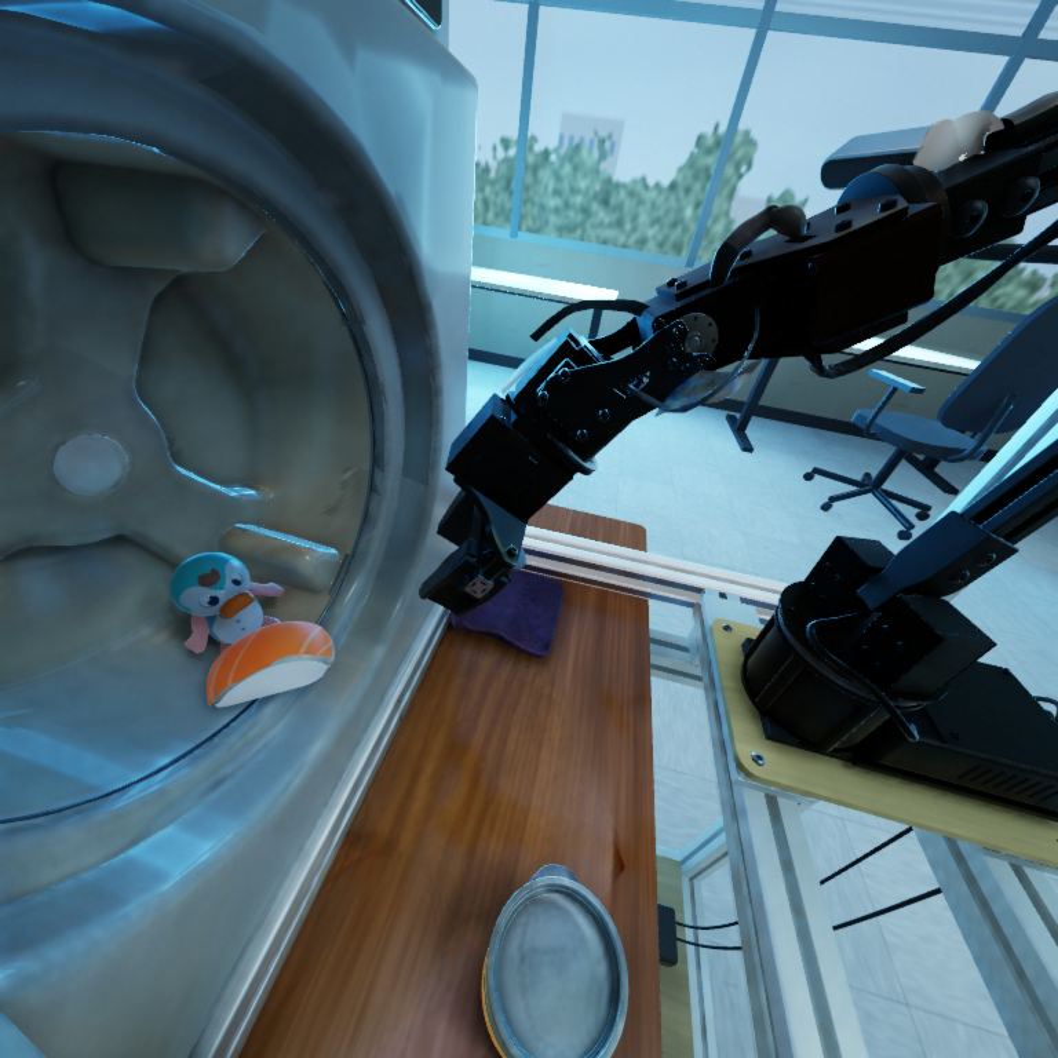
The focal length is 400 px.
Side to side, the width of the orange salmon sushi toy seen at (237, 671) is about 3.5 centimetres.
